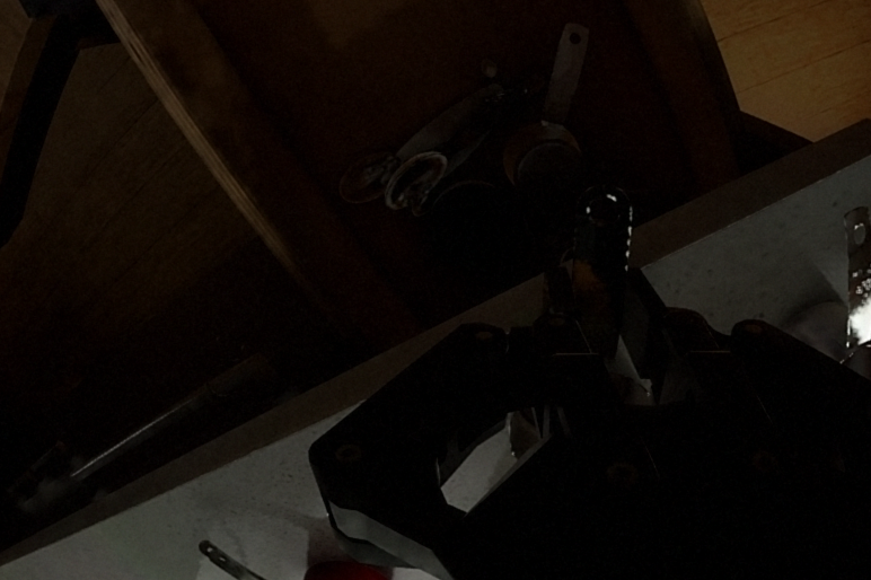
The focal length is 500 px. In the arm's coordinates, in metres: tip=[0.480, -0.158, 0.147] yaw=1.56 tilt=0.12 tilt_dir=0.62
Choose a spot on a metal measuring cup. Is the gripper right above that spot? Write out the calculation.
Metal measuring cup: at (556, 160)
Going straight down, the gripper lands at: (528, 167)
Error right in the picture ≈ 0.018 m
Error up in the picture ≈ 0.004 m
Picture right, in the arm's axes = (cos(yaw), sin(yaw)) = (cos(1.56), sin(1.56)) = (0.011, 1.000)
Picture up, in the arm's axes = (-sin(yaw), cos(yaw)) = (-1.000, 0.011)
Move = error right · picture right + error up · picture up = 0.018 · (0.011, 1.000) + 0.004 · (-1.000, 0.011) = (-0.004, 0.018) m
Goal = tip + move = (0.480, -0.158) + (-0.004, 0.018) = (0.476, -0.140) m
Distance to move = √((-0.004)² + 0.018²) = 0.018 m
Lined up (within 0.02 m)? 0.018 < 0.02, so yes
